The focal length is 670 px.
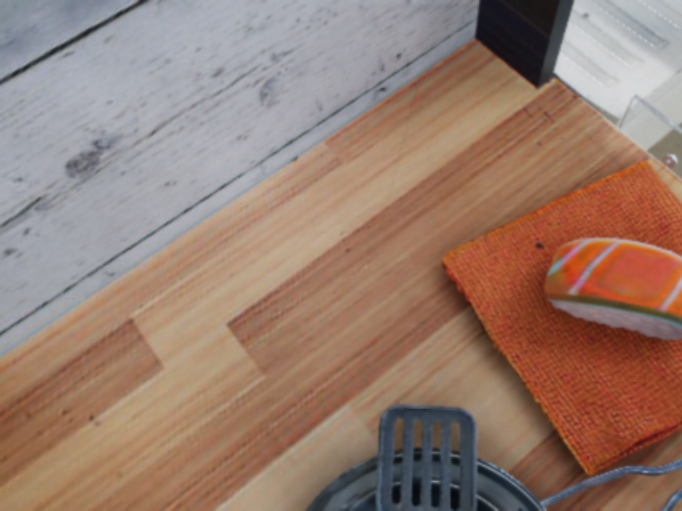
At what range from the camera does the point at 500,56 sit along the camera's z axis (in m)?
0.341

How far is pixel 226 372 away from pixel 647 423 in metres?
0.168

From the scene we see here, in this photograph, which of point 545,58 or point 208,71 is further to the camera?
point 545,58

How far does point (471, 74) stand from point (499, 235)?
3.86 inches

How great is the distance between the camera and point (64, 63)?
20.9 centimetres

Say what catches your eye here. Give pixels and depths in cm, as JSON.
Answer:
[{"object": "silver pot", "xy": [502, 489], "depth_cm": 22.8}]

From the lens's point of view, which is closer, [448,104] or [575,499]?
[575,499]

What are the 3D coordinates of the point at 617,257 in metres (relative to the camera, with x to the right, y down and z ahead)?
(0.105, 0.001, 0.249)

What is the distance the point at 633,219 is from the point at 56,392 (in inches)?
10.12

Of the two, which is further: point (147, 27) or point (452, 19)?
point (452, 19)

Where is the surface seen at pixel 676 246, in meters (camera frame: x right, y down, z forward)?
(0.142, -0.004, 0.278)

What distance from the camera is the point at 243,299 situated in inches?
11.62

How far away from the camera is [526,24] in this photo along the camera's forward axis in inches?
12.18

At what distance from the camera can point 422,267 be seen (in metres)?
0.294

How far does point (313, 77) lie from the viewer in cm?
29.0

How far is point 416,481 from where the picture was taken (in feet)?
0.832

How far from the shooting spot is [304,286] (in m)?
0.295

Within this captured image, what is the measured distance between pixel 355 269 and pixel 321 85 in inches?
3.27
